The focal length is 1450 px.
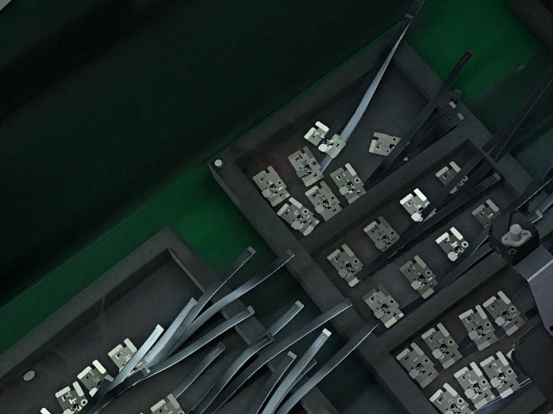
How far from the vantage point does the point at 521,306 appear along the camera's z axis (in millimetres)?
1258

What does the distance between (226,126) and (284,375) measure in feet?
1.044

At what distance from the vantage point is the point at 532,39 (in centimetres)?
138.3

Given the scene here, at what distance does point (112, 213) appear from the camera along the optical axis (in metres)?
1.363

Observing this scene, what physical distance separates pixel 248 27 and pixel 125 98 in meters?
0.141

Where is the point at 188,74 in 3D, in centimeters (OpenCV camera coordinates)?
(-8.7, -13.0, 142.0)

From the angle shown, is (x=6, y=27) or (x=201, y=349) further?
(x=6, y=27)

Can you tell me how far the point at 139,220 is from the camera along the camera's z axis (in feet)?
4.453

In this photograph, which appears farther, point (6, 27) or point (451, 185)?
point (6, 27)

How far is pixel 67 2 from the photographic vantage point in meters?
1.485

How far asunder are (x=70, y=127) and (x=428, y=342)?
0.417m

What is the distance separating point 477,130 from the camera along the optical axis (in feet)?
4.322

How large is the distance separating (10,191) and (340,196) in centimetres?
32.1

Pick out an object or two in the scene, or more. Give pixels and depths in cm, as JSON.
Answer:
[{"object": "dark grey tray", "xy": [390, 114], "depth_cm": 135.0}, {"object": "circuit board", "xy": [490, 365], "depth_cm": 123.6}]

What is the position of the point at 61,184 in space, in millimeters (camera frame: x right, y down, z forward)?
(-206, -21, 1385)

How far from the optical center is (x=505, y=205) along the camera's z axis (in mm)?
1299

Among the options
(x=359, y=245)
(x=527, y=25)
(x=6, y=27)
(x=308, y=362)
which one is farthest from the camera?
(x=6, y=27)

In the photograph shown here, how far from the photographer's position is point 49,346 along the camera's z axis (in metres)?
1.201
